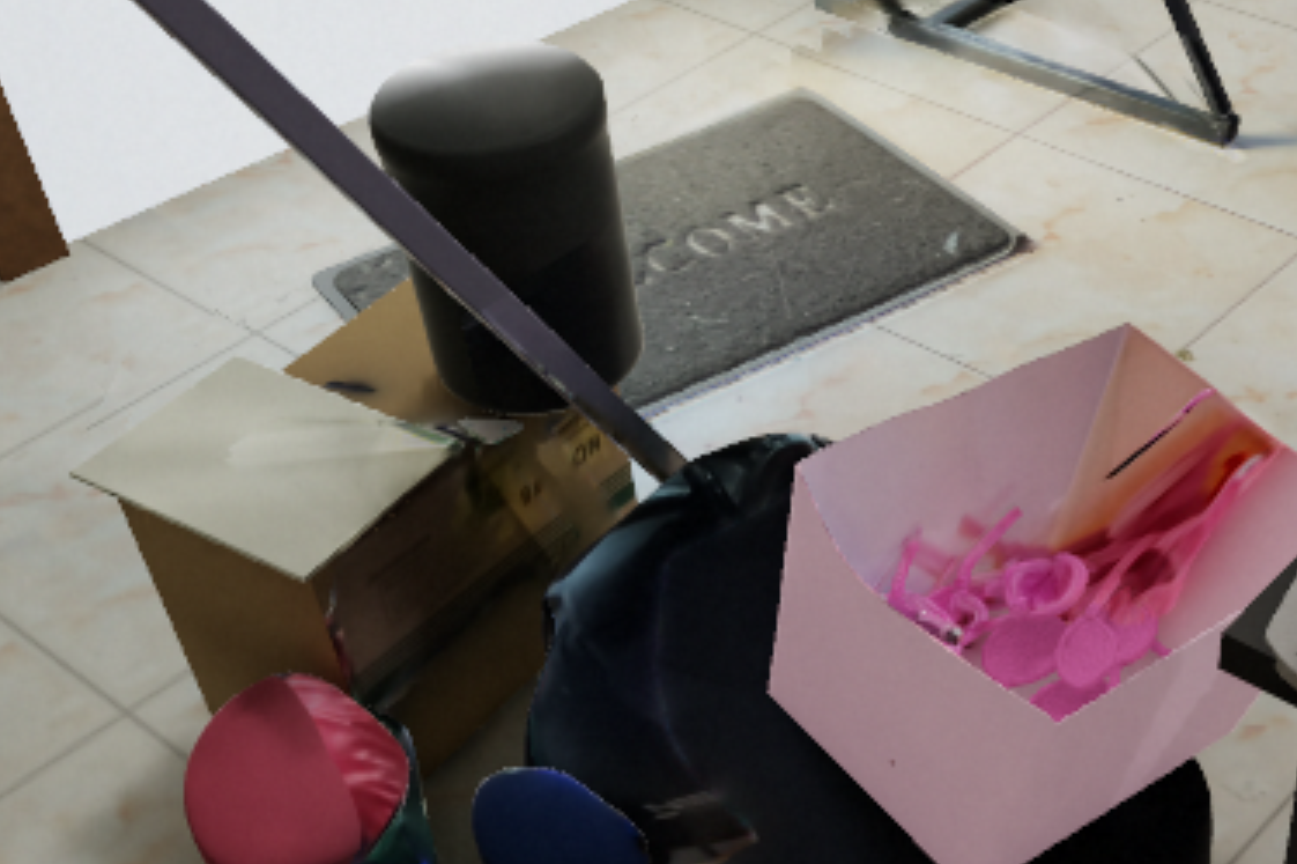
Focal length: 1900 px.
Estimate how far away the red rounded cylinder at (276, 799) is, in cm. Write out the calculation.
Physical size ≈ 14.8 cm
Edge pixels: (193, 749), (370, 855)
Apparent size = sqrt((370 - 193)^2 + (855 - 749)^2) = 206 px
Distance from the camera = focal length * physical size / apparent size = 1900 * 14.8 / 206 = 136.5 cm
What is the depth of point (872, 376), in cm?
187.4
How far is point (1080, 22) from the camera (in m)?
2.390
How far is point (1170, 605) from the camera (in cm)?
130.7
